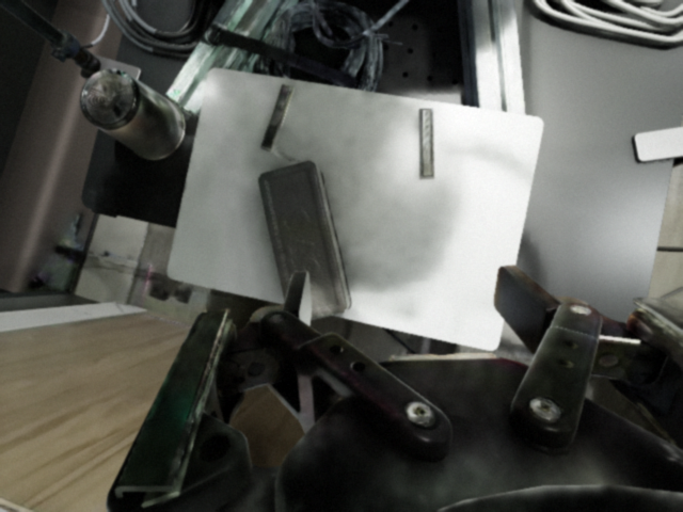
The straight-line distance between the white cable coil near 581,16 and the grey rectangular block near 300,200 is 34 cm.
The distance from the camera to the grey rectangular block near 300,200 is 28 cm.
The small white board near 392,173 is at a depth of 30 cm.
The distance from the camera to point 65,52 comes out to 35 cm.
In camera coordinates, the white cable coil near 581,16 has a depth of 34 cm.
The segment joining point 473,145 and the small white board near 392,173 has a length of 7 cm.
